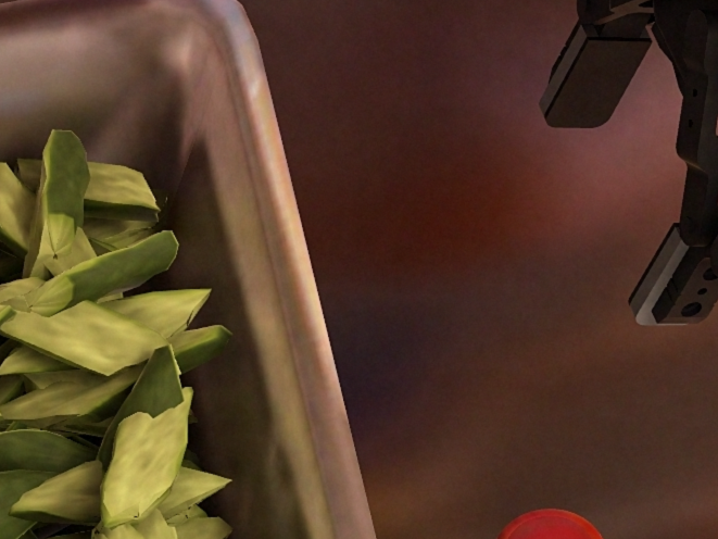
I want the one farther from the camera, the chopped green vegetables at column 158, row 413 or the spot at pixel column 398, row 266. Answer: the spot at pixel column 398, row 266
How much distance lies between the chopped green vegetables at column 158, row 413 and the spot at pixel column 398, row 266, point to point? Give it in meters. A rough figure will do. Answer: 0.3 m
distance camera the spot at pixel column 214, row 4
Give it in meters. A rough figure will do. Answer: 1.6 m
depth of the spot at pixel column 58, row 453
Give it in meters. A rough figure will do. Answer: 1.5 m
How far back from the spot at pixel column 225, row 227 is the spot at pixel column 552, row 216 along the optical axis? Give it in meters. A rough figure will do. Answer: 0.3 m
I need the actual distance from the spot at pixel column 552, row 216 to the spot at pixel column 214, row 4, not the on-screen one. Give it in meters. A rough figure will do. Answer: 0.3 m
